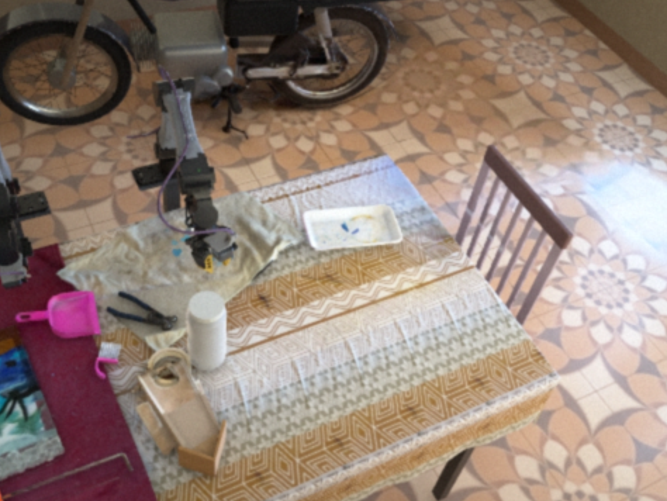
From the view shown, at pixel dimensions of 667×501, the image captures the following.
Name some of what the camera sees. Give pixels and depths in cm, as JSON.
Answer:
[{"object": "white plastic tray", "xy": [324, 235], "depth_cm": 216.6}, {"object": "pink brush", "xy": [104, 353], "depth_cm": 183.2}, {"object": "pink dustpan", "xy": [75, 315], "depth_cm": 189.0}]

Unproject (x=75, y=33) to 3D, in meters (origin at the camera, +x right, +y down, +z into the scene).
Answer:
(-1.034, -0.871, 3.042)

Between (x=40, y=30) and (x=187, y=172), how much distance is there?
1648mm

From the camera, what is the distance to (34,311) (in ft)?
6.043

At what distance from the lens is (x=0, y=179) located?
1.717 meters

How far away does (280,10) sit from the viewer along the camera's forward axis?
316.4 centimetres

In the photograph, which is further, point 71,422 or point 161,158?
point 161,158

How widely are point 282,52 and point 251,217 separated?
1376 mm

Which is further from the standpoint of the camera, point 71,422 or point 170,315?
point 170,315

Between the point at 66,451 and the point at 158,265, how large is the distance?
55.1 centimetres

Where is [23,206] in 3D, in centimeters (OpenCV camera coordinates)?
(-85.1, -12.2, 208.2)

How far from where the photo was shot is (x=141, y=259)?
2030mm

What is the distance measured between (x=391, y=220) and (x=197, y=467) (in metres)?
0.920

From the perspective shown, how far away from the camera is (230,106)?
3357 mm

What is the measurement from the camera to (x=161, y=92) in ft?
5.995

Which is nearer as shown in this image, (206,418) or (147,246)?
(206,418)

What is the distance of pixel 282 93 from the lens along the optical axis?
366.5 cm

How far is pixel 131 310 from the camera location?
1.922 meters
